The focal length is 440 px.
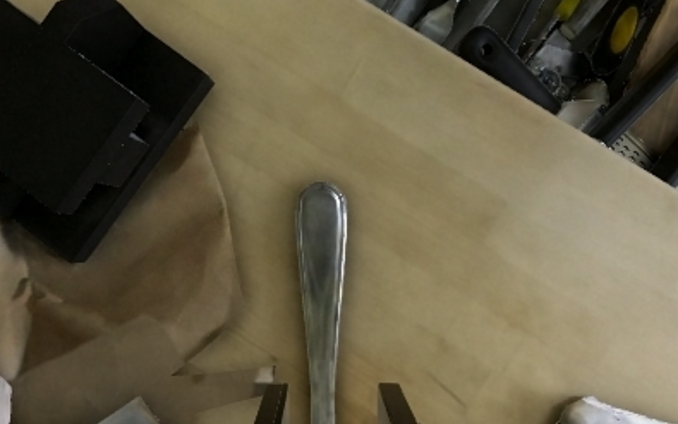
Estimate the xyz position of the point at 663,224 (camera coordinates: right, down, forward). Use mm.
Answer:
(148, 6, 210)

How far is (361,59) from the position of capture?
207 millimetres

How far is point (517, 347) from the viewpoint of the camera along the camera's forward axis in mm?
206

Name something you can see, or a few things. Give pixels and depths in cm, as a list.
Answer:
- knife (313, 248): 19.7 cm

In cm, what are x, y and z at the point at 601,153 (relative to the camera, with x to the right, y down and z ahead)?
(11.9, -2.6, 21.0)

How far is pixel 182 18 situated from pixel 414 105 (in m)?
0.113

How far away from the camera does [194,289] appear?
19.7 cm

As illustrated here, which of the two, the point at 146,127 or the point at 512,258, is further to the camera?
the point at 512,258

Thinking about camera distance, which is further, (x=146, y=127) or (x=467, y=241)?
(x=467, y=241)

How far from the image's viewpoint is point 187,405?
0.198 m

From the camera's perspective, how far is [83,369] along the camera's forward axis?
0.640ft

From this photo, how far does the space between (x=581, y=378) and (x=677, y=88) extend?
26.6 cm

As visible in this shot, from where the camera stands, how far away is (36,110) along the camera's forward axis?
0.508ft

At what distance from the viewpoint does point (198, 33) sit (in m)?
0.204

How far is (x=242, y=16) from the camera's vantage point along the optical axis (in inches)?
8.08

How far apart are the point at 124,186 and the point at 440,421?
17.6cm

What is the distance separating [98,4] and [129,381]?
158mm
